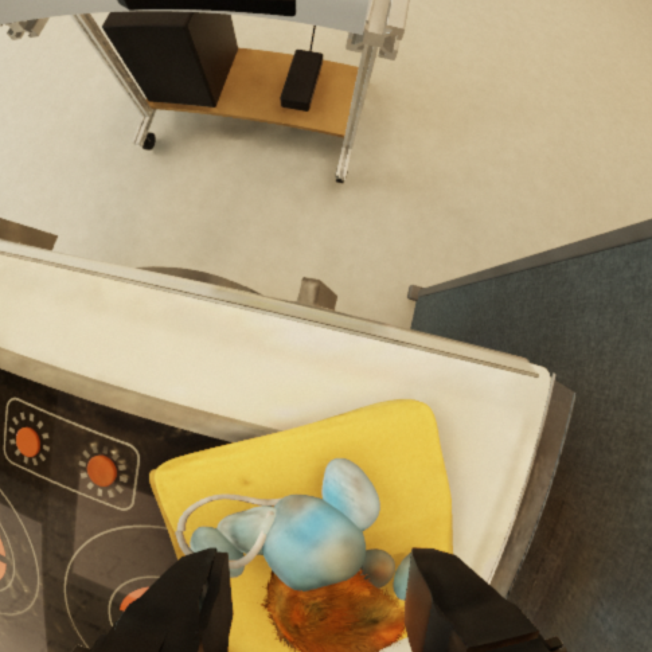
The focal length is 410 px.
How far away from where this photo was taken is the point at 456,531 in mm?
150

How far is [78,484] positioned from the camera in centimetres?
13.8

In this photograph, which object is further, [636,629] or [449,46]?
[449,46]

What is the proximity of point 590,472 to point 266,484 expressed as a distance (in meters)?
0.28

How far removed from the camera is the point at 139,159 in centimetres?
82.1

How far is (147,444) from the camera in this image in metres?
0.14

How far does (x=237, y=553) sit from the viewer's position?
12.5 centimetres

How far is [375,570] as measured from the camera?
12.5cm

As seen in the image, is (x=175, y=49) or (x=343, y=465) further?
(x=175, y=49)

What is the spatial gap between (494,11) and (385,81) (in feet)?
1.60

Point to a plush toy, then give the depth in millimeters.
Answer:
(313, 570), 109 millimeters

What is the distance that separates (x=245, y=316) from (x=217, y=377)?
25mm

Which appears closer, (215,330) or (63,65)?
(215,330)

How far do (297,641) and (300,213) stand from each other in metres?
0.81

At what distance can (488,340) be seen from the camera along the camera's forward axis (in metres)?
0.50

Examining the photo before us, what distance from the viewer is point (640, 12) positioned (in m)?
0.95

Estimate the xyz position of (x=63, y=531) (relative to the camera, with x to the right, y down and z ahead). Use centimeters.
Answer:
(-11.1, 8.9, 13.6)

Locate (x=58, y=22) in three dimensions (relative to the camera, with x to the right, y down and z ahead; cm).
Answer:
(-79.3, -93.1, 82.0)
